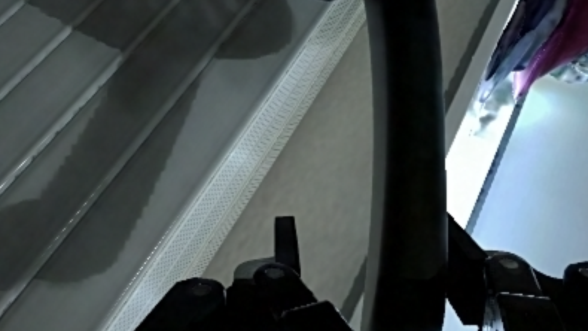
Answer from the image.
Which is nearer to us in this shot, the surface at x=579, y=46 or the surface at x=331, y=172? The surface at x=331, y=172.
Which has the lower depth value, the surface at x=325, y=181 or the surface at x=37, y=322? The surface at x=37, y=322.
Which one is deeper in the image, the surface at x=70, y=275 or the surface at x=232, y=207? The surface at x=232, y=207.
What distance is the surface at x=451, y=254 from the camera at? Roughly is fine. 15 cm.
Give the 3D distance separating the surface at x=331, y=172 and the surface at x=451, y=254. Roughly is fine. 38 cm.
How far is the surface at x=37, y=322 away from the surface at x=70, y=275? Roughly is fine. 4 cm.
